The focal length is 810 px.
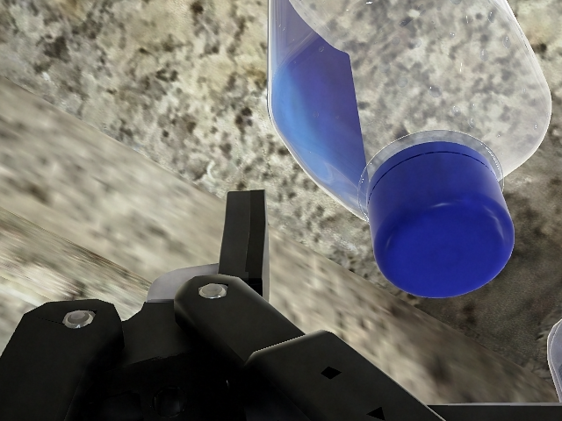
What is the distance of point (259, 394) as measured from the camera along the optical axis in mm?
98

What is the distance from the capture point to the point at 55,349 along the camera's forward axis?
0.106 meters

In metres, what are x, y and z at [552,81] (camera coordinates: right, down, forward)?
(0.116, -0.055, 0.348)

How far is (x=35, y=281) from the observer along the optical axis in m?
0.262

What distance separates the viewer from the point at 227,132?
36.3 centimetres

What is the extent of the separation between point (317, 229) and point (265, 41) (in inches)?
4.14

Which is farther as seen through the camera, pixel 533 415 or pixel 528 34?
pixel 528 34

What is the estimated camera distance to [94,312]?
11.5 centimetres

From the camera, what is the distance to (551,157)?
0.373 meters

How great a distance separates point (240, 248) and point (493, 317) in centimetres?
33.2

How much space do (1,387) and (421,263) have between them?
0.309 ft

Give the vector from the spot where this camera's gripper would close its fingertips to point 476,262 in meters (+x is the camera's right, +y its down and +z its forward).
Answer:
(0.007, 0.009, -0.004)

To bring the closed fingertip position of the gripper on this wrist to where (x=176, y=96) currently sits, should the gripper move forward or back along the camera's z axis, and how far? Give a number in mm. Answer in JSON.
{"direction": "forward", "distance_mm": 179}

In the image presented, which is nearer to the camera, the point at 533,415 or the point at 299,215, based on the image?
the point at 533,415

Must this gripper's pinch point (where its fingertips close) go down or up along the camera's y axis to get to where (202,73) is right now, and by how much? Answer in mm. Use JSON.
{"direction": "up", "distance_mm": 59}

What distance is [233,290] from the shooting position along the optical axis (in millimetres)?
119

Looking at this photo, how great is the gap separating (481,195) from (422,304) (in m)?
0.281

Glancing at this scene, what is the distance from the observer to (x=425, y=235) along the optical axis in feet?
0.535

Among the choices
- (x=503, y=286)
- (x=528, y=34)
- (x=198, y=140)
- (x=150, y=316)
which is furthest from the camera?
(x=503, y=286)

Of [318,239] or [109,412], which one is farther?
[318,239]

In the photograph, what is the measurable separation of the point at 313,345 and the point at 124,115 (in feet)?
0.898

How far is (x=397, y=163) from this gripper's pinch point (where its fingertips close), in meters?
0.014

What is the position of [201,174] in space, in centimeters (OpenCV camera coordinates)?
(-3.7, -1.7, 37.8)

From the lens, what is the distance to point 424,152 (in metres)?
0.171

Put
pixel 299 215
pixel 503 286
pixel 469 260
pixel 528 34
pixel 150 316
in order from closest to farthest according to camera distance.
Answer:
pixel 150 316
pixel 469 260
pixel 528 34
pixel 299 215
pixel 503 286

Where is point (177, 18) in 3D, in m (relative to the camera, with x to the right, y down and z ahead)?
(-0.042, -0.077, 0.328)

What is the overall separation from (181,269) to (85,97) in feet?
0.763
